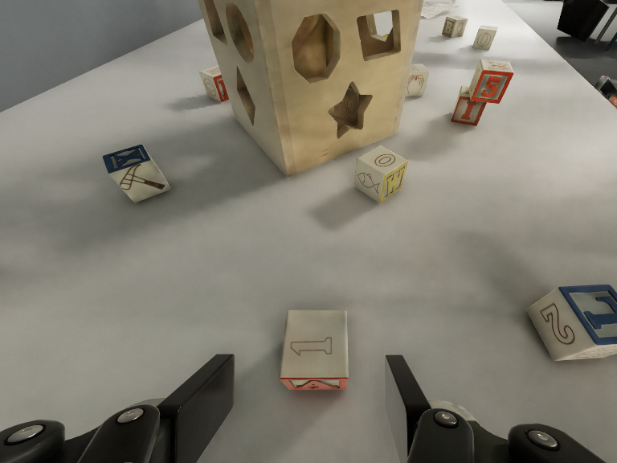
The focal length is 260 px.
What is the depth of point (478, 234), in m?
0.20
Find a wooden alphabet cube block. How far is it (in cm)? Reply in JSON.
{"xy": [493, 89], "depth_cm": 26.1}
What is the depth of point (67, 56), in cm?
37.3
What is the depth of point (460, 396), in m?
0.13
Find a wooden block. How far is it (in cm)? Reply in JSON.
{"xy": [312, 356], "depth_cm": 11.3}
